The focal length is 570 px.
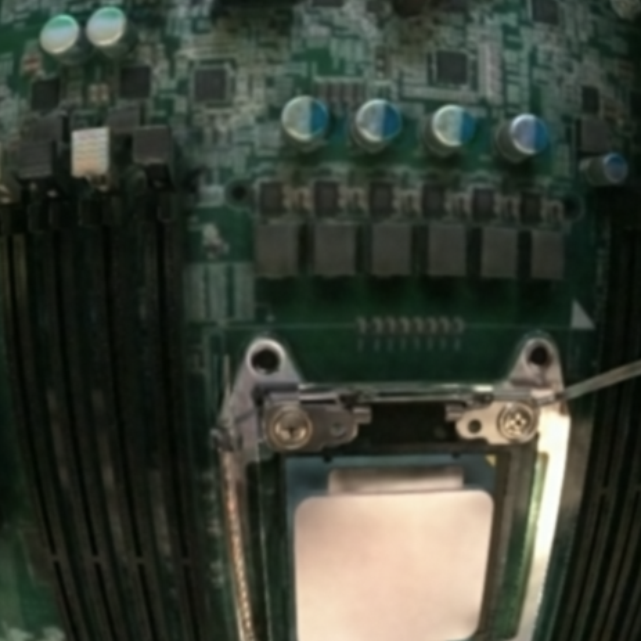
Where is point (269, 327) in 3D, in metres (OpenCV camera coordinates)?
(-0.010, 0.001, 0.109)

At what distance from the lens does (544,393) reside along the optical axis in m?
0.113

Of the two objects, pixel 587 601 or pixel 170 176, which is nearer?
pixel 170 176

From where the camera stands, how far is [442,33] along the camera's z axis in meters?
0.103

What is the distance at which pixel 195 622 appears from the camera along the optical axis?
0.116m

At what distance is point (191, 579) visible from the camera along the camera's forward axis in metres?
0.114

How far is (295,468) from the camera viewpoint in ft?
0.356

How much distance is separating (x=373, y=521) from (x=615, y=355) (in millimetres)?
63

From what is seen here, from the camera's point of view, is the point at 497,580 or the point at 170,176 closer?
the point at 170,176

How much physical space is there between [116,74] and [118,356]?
5.6 cm

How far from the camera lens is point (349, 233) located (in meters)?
0.101

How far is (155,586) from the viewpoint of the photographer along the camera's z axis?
11.0 cm

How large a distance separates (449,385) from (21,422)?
0.087 m

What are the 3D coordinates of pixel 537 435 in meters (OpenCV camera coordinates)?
(0.047, 0.024, 0.115)

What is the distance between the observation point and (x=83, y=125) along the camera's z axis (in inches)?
3.99

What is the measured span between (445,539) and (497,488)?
1.6cm
